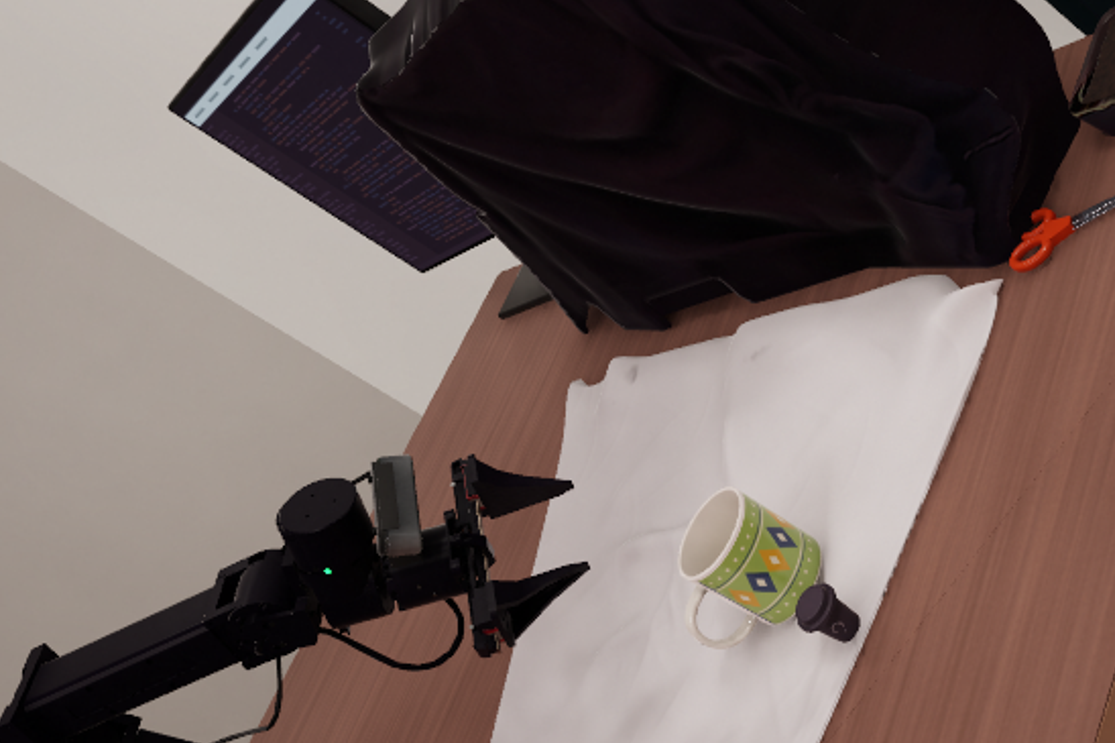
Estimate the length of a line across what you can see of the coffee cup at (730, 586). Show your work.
Physical size ≈ 11.4 cm
Edges: (696, 640), (777, 514)
Size in the image = √((777 − 696)² + (640 − 514)²) = 150 px
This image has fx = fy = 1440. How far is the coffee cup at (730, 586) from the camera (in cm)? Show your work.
Distance = focal length × physical size / size in the image = 1440 × 11.4 / 150 = 109.4 cm
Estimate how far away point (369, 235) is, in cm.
222.0
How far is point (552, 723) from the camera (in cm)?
133.4
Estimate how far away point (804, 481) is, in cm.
121.4
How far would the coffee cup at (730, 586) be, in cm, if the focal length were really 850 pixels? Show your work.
Distance = focal length × physical size / size in the image = 850 × 11.4 / 150 = 64.6 cm
